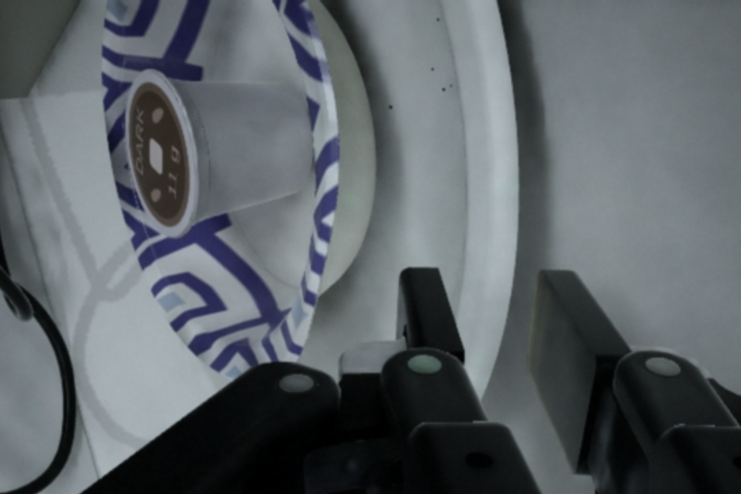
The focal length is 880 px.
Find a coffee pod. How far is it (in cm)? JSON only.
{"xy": [191, 153], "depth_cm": 24.7}
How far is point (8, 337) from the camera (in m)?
0.577
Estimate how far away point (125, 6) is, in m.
0.294
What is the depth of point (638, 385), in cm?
12.0
